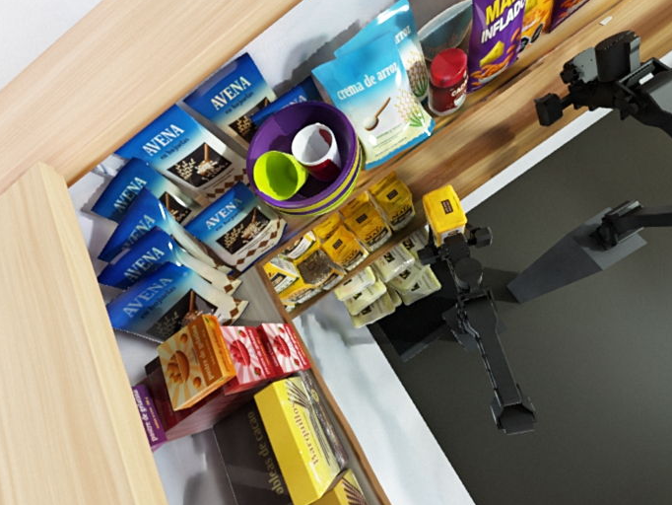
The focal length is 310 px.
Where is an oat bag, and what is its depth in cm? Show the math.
Location: (230, 113)
Edges: (215, 125), (258, 68)
Size in pixels = √((258 − 215)² + (125 − 68)²) = 71 px
Actual size ≈ 14.8 cm
Depth = focal length × actual size ÷ size in pixels = 310 × 14.8 ÷ 71 = 64.6 cm
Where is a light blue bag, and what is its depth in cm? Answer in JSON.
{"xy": [370, 74], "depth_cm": 61.1}
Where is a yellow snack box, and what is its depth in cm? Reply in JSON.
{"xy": [279, 405], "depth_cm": 45.4}
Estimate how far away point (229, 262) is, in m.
0.693
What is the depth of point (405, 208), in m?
0.957
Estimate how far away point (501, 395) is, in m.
0.640
